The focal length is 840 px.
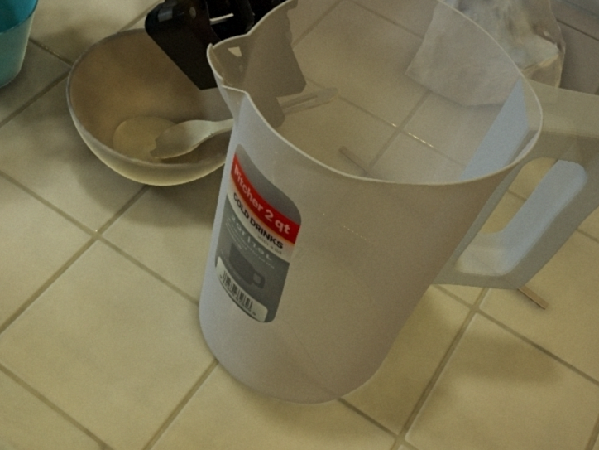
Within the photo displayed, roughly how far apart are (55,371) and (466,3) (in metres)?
0.433

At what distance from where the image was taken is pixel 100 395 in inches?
18.40

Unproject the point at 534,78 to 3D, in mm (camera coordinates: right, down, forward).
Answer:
(181, -114, 674)

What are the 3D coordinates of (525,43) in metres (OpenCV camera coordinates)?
(0.177, -0.143, 0.680)

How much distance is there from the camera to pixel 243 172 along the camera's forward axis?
1.226ft

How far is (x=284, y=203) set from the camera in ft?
1.178

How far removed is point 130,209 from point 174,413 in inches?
5.77

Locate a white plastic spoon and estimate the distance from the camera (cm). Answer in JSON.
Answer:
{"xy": [165, 148], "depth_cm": 57.7}

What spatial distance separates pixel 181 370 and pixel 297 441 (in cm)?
7.7

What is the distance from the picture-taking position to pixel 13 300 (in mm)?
491

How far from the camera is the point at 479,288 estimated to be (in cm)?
57.2

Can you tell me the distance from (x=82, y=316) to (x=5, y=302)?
0.047 m

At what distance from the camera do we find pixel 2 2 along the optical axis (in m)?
0.600

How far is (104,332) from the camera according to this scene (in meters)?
0.491

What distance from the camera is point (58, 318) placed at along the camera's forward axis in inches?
19.29

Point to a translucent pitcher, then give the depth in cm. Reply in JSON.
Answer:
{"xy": [337, 229], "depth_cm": 35.7}
